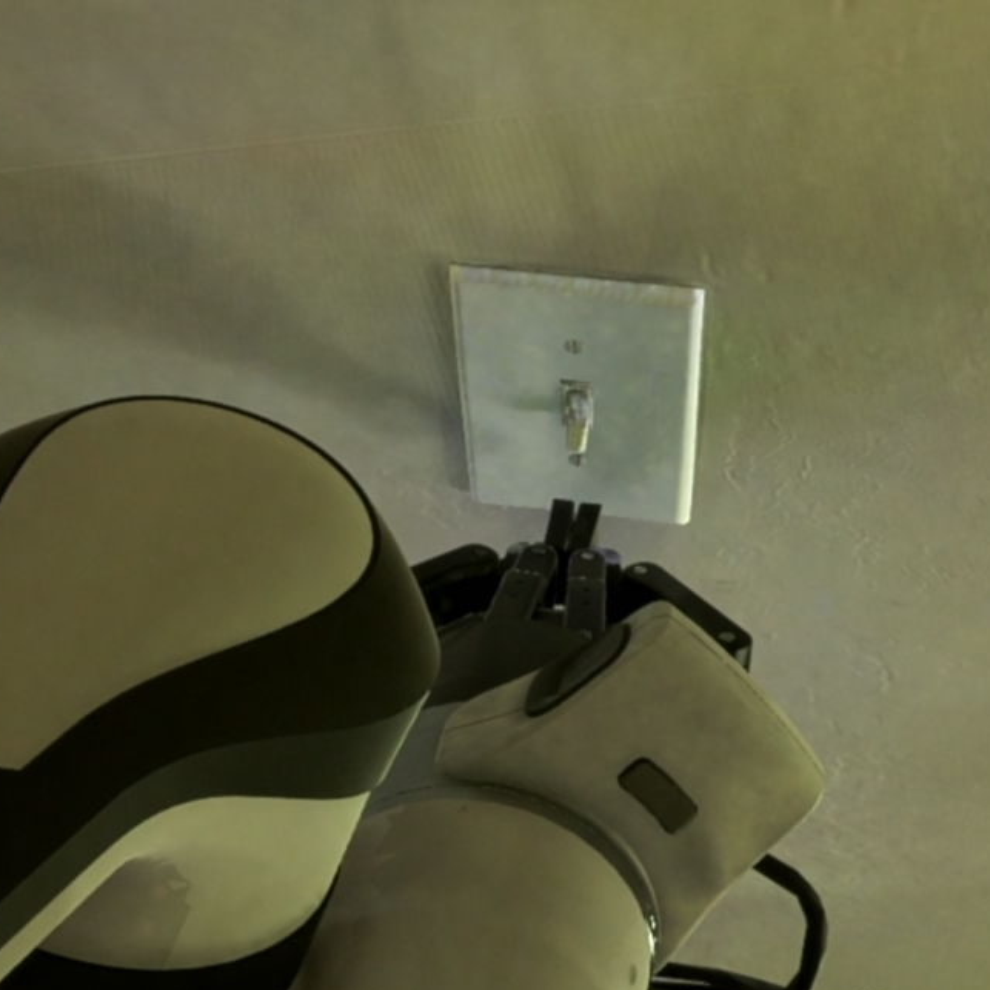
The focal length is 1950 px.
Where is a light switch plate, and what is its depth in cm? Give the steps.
Position in the image: (595, 342)
Opposite edges: (459, 383), (695, 406)
Apparent size = √((695 - 459)² + (406 - 383)²) = 237 px
Real size ≈ 7.9 cm
Distance from the camera = focal length · real size / apparent size = 1950 · 7.9 / 237 = 65.0 cm
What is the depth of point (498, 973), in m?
0.407
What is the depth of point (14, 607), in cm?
32.5
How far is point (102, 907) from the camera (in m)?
0.356
